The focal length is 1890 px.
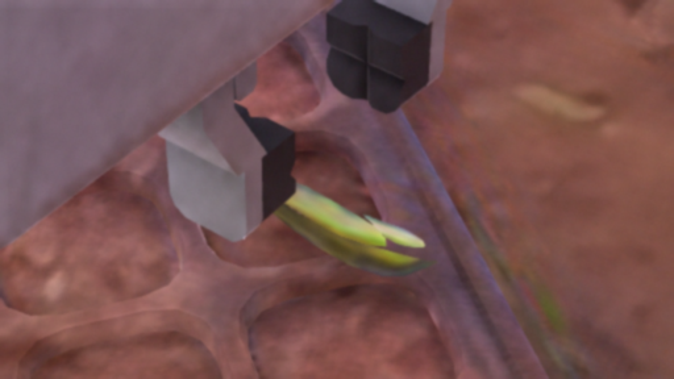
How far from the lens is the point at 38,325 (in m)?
0.358

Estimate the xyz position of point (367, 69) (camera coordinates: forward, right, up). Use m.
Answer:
(0.361, 0.006, 0.023)

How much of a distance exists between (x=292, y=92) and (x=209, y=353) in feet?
0.259

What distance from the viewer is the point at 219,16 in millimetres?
280

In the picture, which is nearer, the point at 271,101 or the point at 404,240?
the point at 404,240

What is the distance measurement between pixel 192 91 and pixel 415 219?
10.5 cm

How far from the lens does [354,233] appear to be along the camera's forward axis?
0.370 meters

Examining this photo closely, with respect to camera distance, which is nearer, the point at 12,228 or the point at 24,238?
the point at 12,228

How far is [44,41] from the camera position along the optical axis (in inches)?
9.83

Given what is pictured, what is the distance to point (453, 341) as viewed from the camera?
1.164 ft

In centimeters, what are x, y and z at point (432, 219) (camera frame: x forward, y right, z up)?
(37.8, 1.9, -0.6)

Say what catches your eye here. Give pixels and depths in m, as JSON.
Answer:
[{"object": "yellow-green plant scrap", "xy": [349, 234], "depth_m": 0.370}]

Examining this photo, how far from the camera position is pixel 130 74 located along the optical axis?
268mm

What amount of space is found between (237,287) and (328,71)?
45 millimetres

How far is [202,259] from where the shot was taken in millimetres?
371

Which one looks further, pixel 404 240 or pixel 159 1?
pixel 404 240

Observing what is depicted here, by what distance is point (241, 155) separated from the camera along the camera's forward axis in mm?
319
